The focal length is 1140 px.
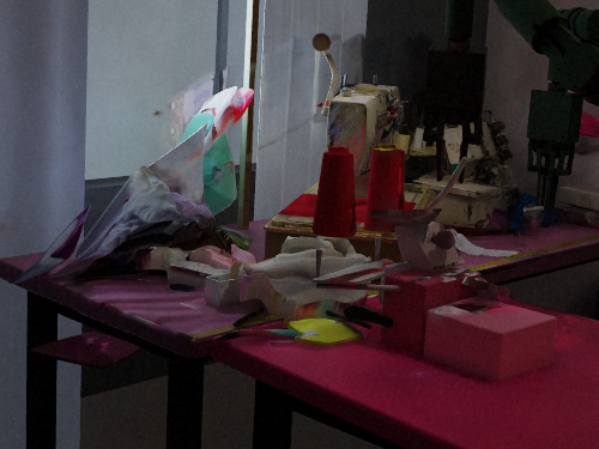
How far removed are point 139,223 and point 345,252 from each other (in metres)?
0.32

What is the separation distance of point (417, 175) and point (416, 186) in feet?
1.03

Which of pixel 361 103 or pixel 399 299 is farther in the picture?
pixel 361 103

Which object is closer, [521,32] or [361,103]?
[521,32]

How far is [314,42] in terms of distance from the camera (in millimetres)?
1869

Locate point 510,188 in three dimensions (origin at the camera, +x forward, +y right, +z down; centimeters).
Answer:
(237.1, 43.8, -7.5)

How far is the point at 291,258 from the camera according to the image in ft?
5.63

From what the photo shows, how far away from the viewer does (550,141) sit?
7.168 ft

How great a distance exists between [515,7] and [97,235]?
726mm

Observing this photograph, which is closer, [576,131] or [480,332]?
[480,332]

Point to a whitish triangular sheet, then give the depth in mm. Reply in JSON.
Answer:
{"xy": [187, 181], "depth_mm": 1895}

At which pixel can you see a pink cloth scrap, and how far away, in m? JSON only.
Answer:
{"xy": [206, 259], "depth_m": 1.793}

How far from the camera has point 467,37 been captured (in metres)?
1.80

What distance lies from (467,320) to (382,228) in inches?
7.41

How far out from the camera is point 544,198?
87.37 inches

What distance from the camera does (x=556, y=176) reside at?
219.7 centimetres

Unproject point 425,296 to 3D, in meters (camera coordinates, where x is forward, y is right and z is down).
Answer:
(1.471, 0.162, 0.092)

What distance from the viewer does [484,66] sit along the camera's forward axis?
181.1cm

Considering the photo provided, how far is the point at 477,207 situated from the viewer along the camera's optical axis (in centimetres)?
226.7

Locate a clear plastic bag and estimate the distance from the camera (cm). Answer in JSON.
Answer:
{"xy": [158, 213], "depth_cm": 179.1}
